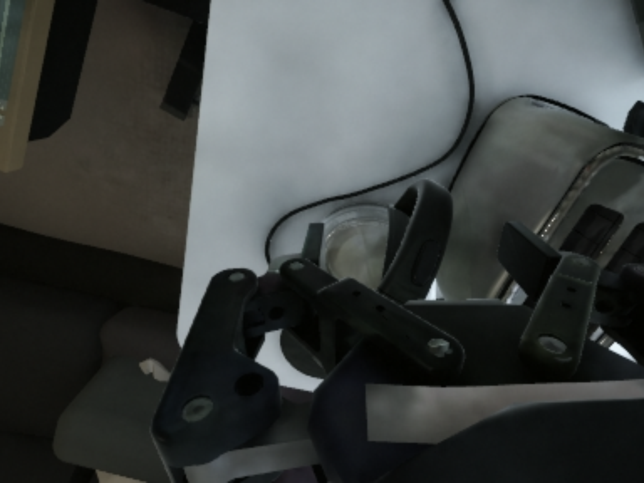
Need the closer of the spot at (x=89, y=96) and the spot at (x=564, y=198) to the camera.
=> spot at (x=564, y=198)
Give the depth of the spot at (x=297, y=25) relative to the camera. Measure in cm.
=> 35.7
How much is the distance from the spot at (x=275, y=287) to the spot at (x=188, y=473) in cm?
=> 5.4
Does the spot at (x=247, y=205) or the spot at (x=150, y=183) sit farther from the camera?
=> spot at (x=150, y=183)
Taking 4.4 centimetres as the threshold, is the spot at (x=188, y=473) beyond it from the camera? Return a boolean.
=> true
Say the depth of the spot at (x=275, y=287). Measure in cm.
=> 11.2
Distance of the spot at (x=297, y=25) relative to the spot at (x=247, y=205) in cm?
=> 21.9
